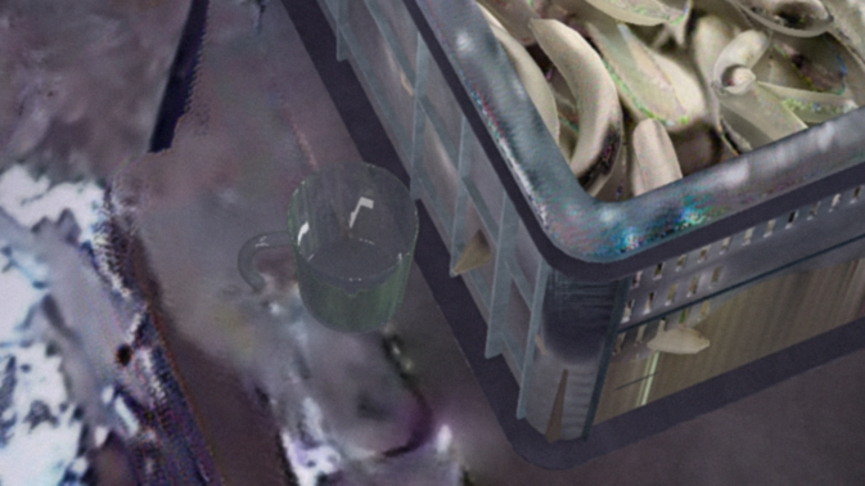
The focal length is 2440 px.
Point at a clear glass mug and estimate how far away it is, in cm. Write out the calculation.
Location: (355, 286)
Edges: (305, 305), (379, 167)
Apparent span = √((379 − 305)² + (305 − 167)²) = 157 px
Real span ≈ 10.1 cm
Depth = focal length × real span / apparent span = 2440 × 10.1 / 157 = 157.0 cm
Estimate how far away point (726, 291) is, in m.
1.397
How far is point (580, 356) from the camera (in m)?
1.378
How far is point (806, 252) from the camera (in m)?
1.406
